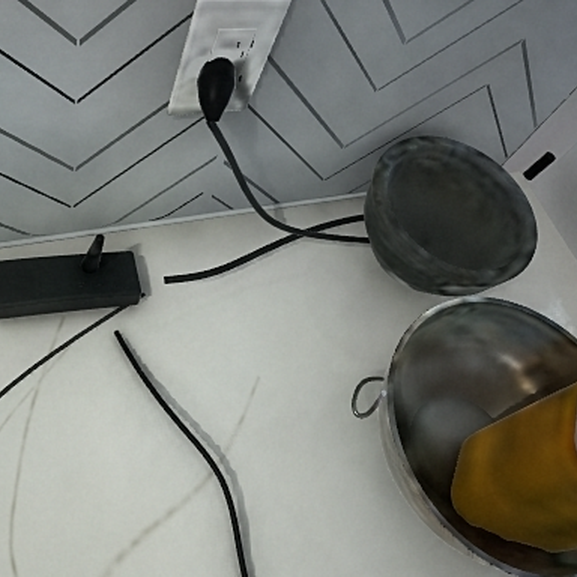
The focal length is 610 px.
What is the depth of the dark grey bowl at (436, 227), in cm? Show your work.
Real size ≈ 19.7 cm
Edges: (366, 192), (536, 249)
Apparent size = √((536 − 366)² + (249 − 192)²) = 179 px
Distance = focal length × real size / apparent size = 610 × 19.7 / 179 = 67.1 cm
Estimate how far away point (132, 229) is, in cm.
69.7
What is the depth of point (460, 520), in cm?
60.9
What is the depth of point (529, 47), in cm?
64.0
